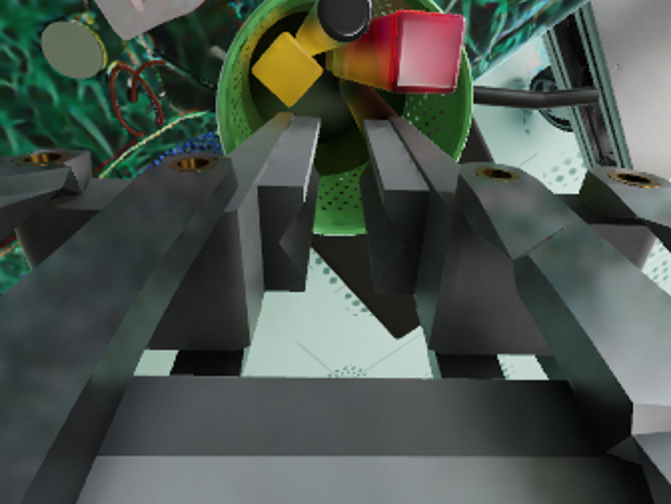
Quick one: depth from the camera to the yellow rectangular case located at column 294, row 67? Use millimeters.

Its depth is about 122 mm.

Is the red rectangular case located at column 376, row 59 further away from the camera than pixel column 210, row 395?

yes

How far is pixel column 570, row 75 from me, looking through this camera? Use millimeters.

649 mm or so.

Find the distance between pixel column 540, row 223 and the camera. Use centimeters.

Roughly 3.7 cm.

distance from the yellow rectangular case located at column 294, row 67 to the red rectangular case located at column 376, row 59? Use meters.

Roughly 0.040 m.

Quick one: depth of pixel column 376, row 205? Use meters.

Looks like 0.086 m.

